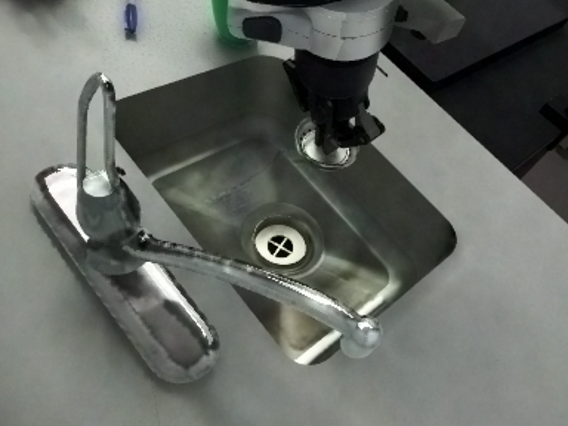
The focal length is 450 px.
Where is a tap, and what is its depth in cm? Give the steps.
Position in the image: (96, 209)
Edges: (81, 92), (116, 242)
Size in pixels = √((116 − 81)² + (242 − 92)²) = 154 px
Real size ≈ 11.3 cm
Distance from the camera = focal length × real size ÷ size in pixels = 450 × 11.3 ÷ 154 = 33.0 cm
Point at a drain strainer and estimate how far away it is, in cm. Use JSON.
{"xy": [321, 161], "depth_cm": 52.4}
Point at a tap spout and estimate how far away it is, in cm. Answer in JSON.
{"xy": [336, 314], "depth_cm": 29.1}
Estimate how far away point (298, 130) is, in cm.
52.3
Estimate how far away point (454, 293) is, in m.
0.496
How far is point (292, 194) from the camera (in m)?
0.696
